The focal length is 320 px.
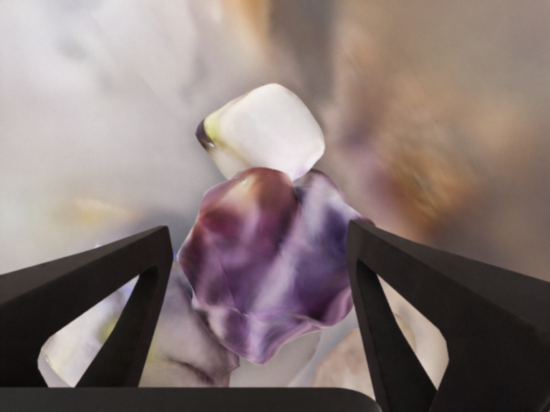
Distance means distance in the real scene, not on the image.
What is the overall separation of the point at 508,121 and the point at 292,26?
0.069 meters

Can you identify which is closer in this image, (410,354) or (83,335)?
(410,354)

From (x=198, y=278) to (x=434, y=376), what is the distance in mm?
123

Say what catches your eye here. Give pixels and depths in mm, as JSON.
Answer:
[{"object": "purple vegetable scraps", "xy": [256, 245], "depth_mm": 122}, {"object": "vegetable scrap", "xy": [293, 139], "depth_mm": 122}]

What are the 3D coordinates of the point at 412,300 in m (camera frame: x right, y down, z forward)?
(0.027, 0.018, 0.062)

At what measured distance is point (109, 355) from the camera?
0.279 feet

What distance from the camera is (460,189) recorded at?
0.097m

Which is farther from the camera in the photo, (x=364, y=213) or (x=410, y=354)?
(x=364, y=213)

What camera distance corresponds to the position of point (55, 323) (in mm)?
57

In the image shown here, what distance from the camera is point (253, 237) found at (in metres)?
0.121

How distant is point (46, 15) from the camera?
0.128m

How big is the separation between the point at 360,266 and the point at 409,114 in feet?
0.155

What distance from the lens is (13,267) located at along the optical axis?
131mm

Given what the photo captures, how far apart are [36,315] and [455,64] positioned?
9.7cm

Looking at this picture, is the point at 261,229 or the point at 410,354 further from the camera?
the point at 261,229

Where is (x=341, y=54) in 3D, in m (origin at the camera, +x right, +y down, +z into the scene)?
(0.020, -0.046, 0.096)

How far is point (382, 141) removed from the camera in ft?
0.357

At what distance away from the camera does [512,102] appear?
0.069 meters
